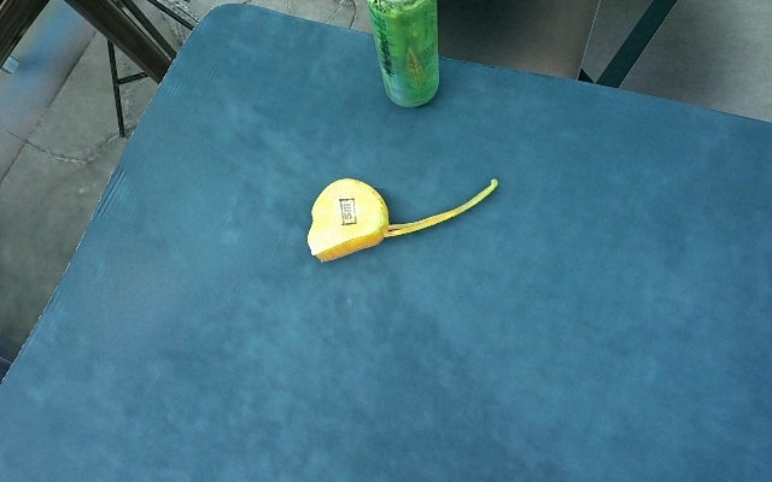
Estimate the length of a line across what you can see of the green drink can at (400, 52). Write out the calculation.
Physical size ≈ 5.6 cm
Edges: (377, 53), (437, 52)
Size in the image = √((437 - 377)² + (53 - 52)²) = 60 px
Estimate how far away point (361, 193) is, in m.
0.400
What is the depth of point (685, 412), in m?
0.349
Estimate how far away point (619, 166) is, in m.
0.413
